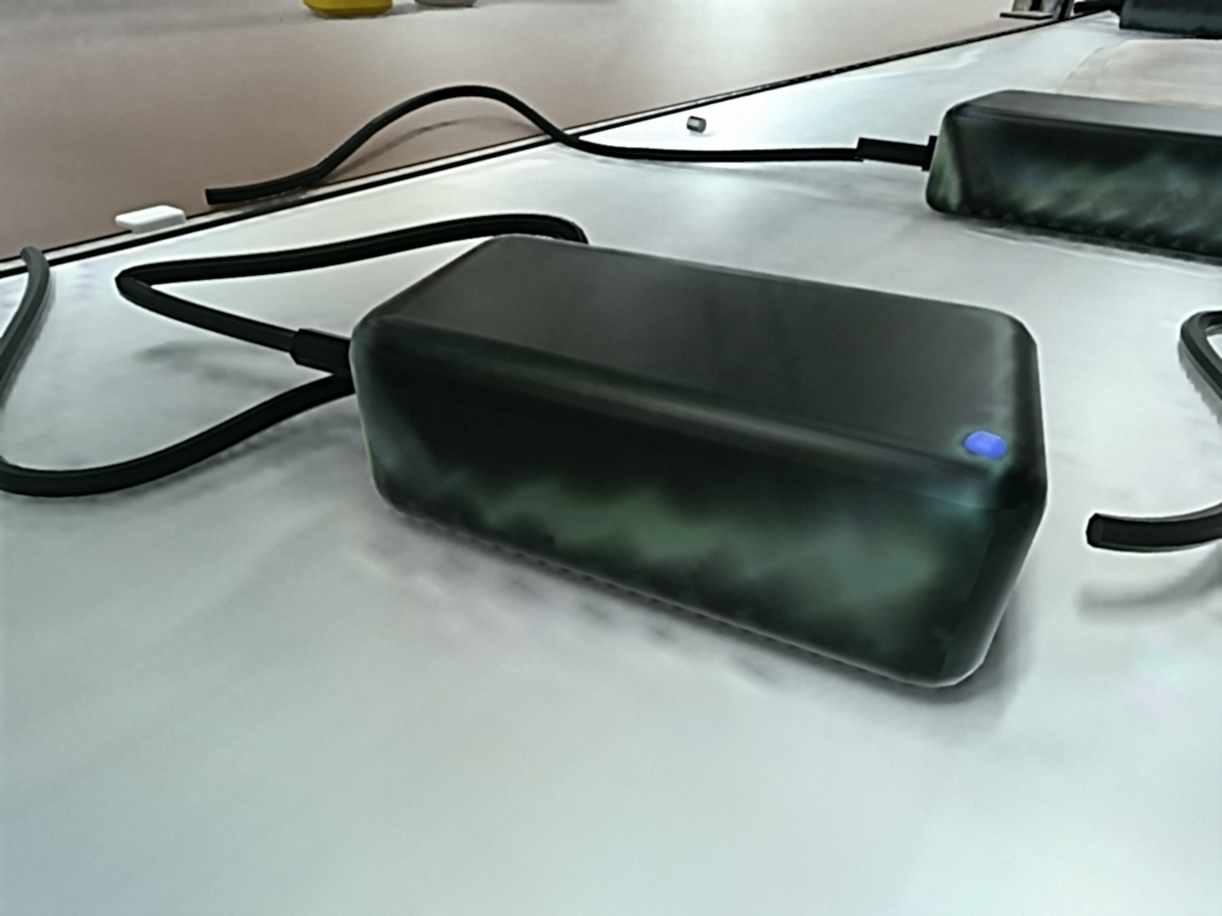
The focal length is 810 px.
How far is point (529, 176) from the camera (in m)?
0.272
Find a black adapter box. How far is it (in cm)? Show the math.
Position in the image: (717, 460)
Edge pixels: (380, 304), (1039, 526)
Span in the image = √((1039 - 380)² + (526 - 304)²) = 695 px
True span ≈ 8.2 cm
Distance = focal length · true span / span in the image = 810 · 8.2 / 695 = 9.6 cm
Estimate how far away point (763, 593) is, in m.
0.095
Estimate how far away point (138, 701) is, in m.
0.093
